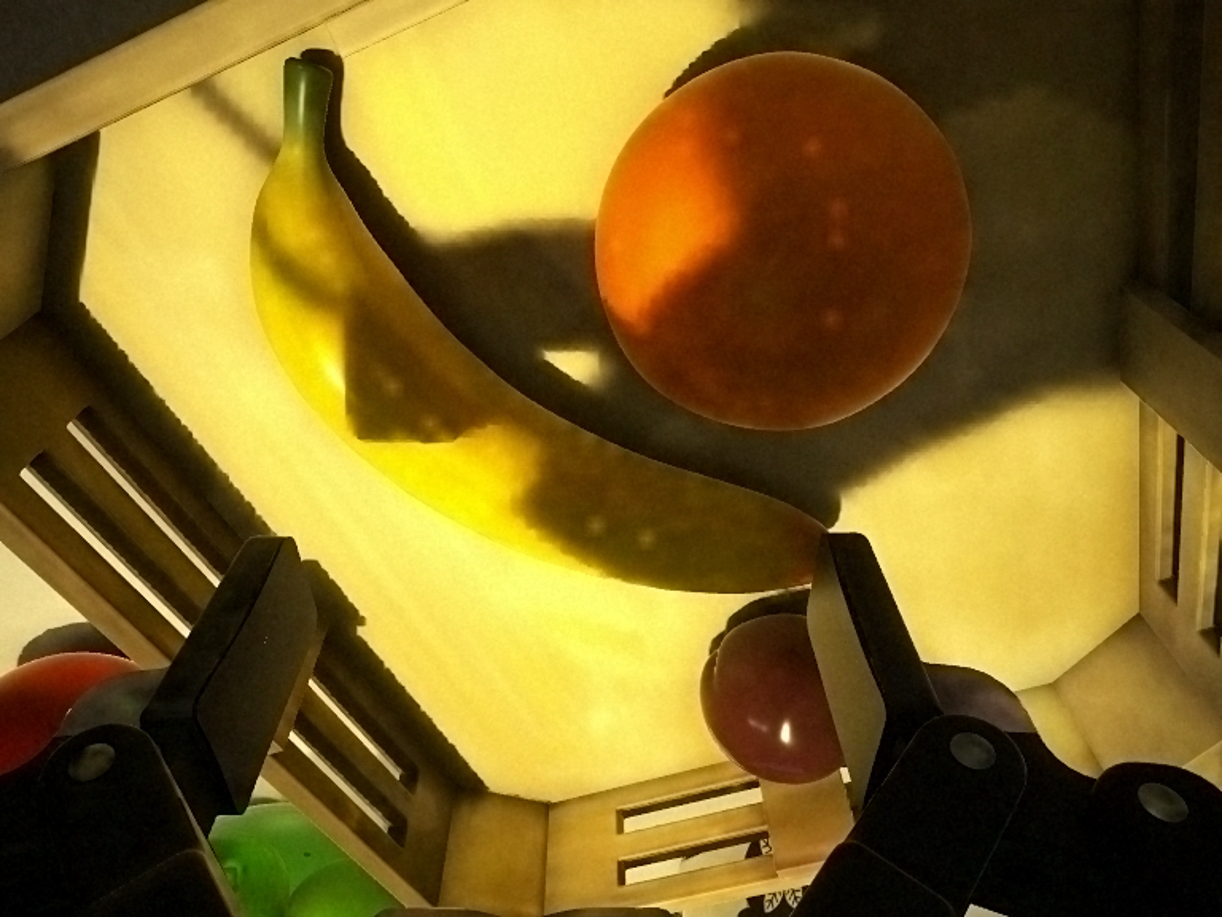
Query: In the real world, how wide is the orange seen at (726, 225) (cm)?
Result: 6.6 cm.
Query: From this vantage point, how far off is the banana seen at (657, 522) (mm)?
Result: 203 mm.
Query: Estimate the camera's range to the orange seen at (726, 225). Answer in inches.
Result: 5.0 in.
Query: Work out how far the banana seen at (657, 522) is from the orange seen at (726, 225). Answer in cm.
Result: 9.3 cm.
